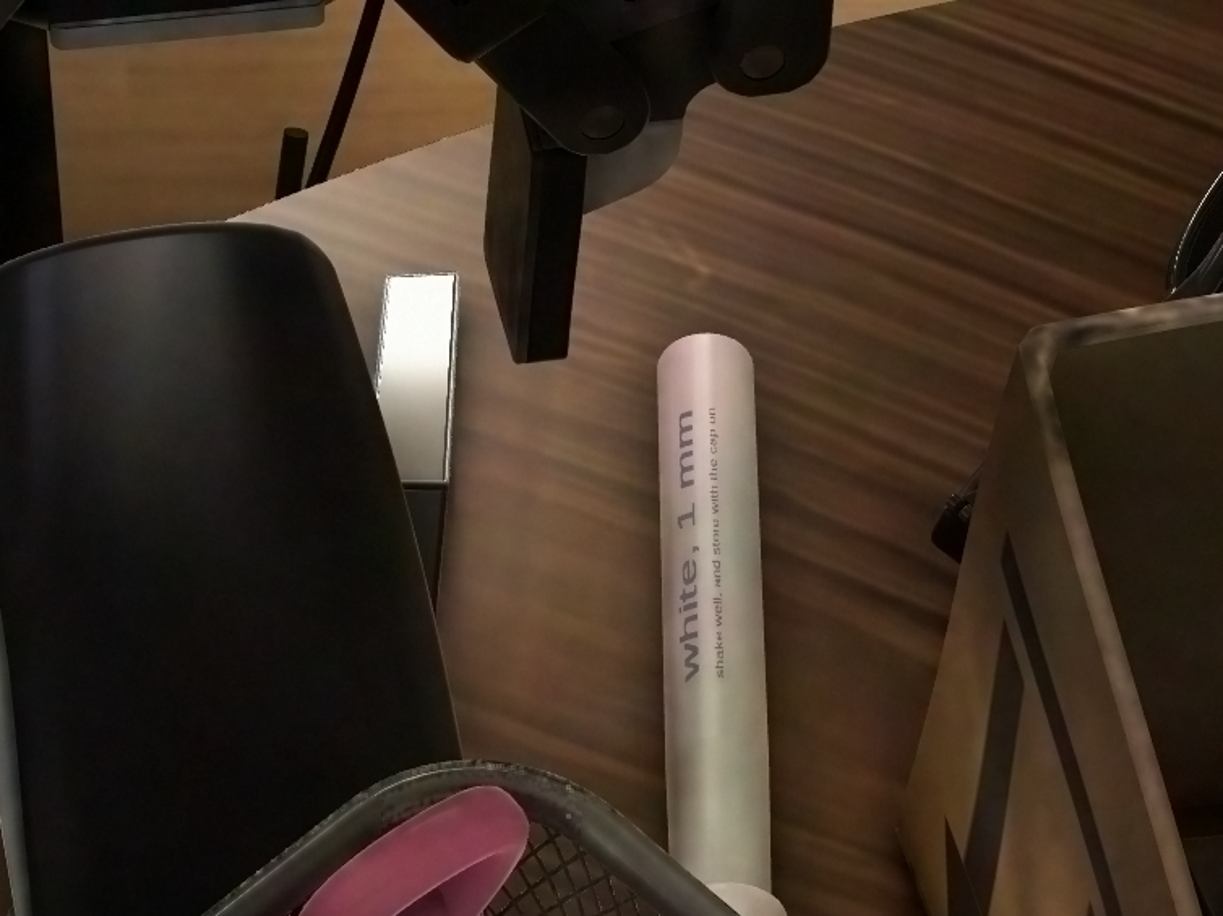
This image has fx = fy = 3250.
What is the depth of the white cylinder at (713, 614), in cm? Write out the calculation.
Real size ≈ 1.4 cm
Endpoints: (662, 616), (762, 613)
Size in the image = √((762 − 662)² + (616 − 613)²) = 100 px
Depth = focal length × real size / size in the image = 3250 × 1.4 / 100 = 45.5 cm
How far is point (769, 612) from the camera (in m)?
0.484
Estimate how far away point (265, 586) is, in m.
0.437
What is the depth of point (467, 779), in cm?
32.8
